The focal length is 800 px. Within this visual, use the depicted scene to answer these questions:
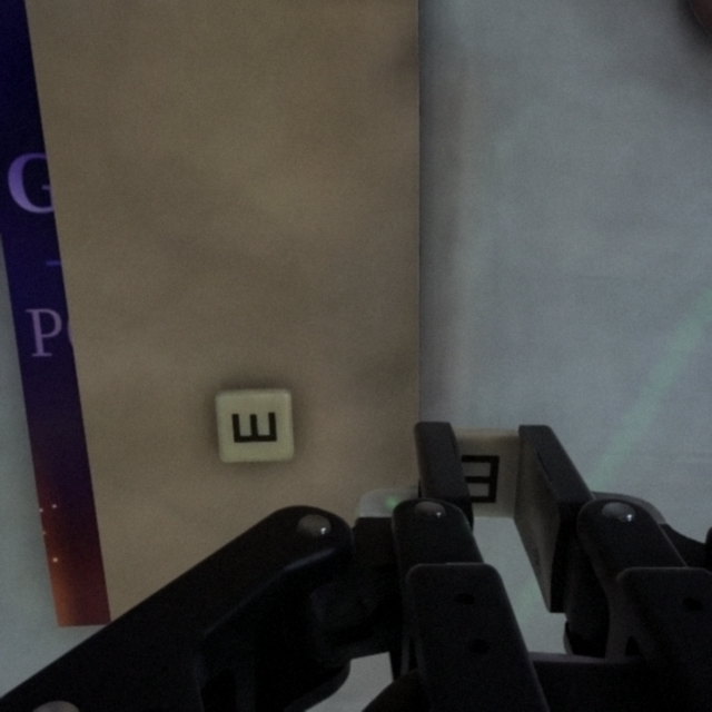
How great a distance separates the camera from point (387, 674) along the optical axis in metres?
0.271

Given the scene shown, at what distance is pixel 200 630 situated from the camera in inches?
3.80

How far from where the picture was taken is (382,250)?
0.198 metres

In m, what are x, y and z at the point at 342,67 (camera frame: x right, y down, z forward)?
(-0.003, -0.067, 0.186)

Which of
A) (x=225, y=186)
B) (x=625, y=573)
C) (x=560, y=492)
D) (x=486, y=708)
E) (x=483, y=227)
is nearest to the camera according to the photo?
(x=486, y=708)

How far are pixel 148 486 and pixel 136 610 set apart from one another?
12.2 centimetres

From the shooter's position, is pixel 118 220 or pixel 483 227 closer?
pixel 118 220

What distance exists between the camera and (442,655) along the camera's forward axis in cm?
8.6

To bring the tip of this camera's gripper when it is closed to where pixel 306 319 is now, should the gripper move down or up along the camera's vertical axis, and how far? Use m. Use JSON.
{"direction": "up", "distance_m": 0.033}

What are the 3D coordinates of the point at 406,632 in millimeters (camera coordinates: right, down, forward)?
(7, 36, 104)

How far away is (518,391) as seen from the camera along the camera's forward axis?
0.791 ft

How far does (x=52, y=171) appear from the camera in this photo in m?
0.193

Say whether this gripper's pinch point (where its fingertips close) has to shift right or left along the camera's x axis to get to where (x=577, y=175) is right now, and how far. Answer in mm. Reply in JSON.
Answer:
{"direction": "right", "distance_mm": 35}

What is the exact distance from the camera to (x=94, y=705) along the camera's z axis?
84 mm

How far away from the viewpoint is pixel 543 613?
0.264 m

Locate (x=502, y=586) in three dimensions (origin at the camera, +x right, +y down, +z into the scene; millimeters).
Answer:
(18, 29, 99)

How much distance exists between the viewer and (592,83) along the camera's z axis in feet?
0.706

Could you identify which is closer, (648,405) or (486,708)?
(486,708)

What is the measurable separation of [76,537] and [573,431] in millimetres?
148

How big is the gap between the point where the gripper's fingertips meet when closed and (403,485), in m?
0.048

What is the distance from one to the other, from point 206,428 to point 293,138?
78 millimetres

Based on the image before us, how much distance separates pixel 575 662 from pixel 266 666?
5.0 centimetres

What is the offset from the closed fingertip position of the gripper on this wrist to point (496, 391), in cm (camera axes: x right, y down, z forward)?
(1.6, -1.4, 6.8)

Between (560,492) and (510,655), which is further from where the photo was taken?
(560,492)

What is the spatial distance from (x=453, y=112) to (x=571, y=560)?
13.1cm

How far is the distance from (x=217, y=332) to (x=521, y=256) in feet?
0.291

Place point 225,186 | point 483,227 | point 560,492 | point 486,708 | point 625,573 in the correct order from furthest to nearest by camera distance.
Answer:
point 483,227
point 225,186
point 560,492
point 625,573
point 486,708
